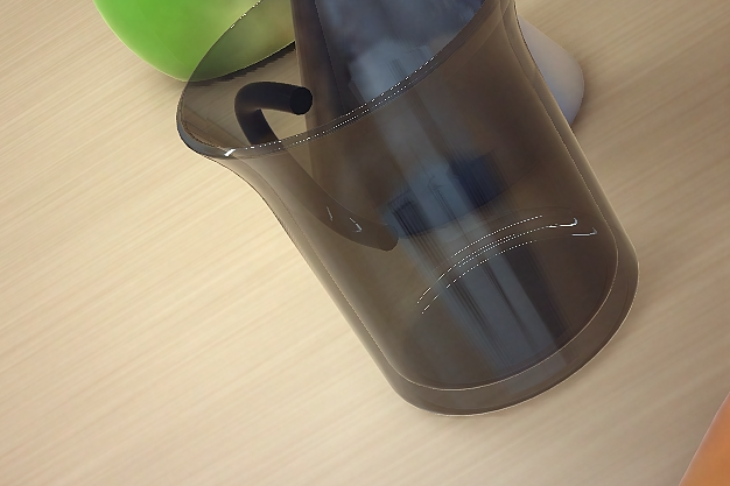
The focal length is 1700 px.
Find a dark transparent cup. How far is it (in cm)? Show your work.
Position in the image: (381, 181)
Endpoints: (314, 274), (544, 80)
Size in the image = sqrt((544 - 314)**2 + (274 - 80)**2) = 301 px
Actual size ~ 4.8 cm
Distance = focal length * actual size / size in the image = 1700 * 4.8 / 301 = 27.1 cm
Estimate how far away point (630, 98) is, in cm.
33.4
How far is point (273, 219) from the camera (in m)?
0.371
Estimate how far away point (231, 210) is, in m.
0.384
